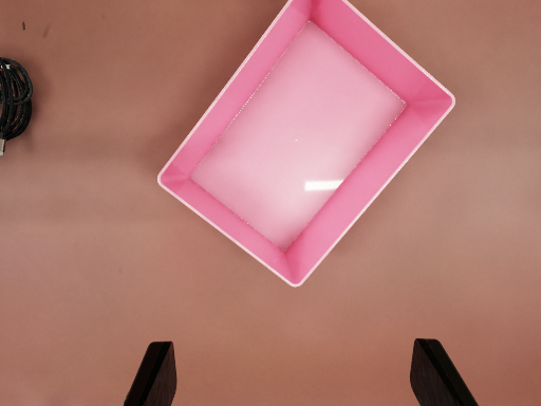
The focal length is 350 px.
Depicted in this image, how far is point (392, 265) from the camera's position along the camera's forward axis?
59.0cm

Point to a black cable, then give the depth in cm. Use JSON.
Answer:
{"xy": [29, 82], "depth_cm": 50.5}

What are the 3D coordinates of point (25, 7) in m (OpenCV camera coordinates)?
(-0.358, -0.285, 0.509)

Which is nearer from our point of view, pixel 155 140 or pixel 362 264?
pixel 155 140

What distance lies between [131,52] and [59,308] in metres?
0.436

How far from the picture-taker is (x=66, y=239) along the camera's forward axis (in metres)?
0.570

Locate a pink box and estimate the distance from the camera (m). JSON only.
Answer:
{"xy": [299, 105], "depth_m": 0.538}

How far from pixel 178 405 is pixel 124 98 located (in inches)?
21.06

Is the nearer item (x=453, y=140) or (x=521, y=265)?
(x=453, y=140)

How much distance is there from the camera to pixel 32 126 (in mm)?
538

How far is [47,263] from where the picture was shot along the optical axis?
57.6 centimetres

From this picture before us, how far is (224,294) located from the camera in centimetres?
59.2

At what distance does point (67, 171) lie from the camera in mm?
551

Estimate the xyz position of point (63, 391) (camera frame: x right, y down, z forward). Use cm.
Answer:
(-36.6, 33.4, 61.6)

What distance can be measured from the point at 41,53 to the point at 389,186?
0.572 meters

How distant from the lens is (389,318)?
0.607 metres

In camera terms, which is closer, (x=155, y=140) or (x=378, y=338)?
(x=155, y=140)

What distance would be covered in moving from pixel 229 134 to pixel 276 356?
0.391m

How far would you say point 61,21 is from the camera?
513 millimetres
